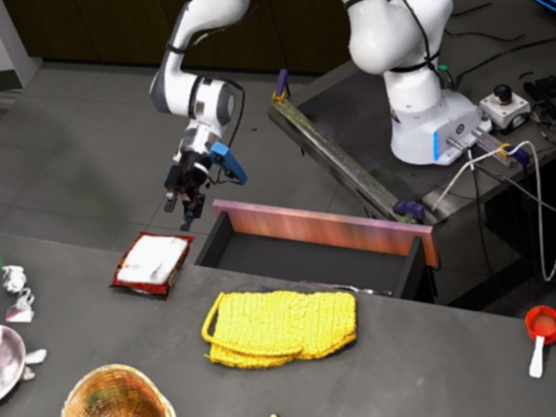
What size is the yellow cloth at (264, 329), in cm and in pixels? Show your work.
Real span ≈ 30.5 cm
Edge pixels: (201, 331), (356, 328)
Span in the image = √((356 − 201)² + (331 − 328)²) = 155 px
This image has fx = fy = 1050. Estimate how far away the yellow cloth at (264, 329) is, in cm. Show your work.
Depth = focal length × real span / span in the image = 1050 × 30.5 / 155 = 206.6 cm
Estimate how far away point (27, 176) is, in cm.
413.4
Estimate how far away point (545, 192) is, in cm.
301.2
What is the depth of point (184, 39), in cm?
231.7
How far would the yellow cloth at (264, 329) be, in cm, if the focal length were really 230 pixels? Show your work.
Depth = focal length × real span / span in the image = 230 × 30.5 / 155 = 45.3 cm
